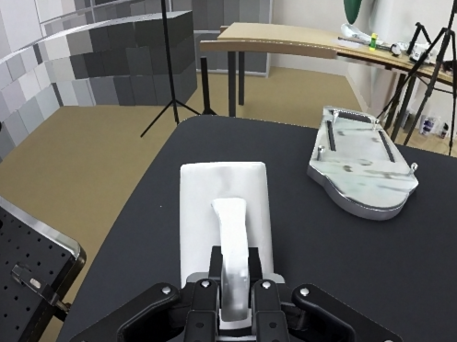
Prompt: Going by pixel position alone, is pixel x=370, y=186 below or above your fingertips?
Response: above

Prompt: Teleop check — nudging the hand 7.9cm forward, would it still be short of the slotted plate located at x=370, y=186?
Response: yes

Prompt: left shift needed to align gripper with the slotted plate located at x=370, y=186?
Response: no

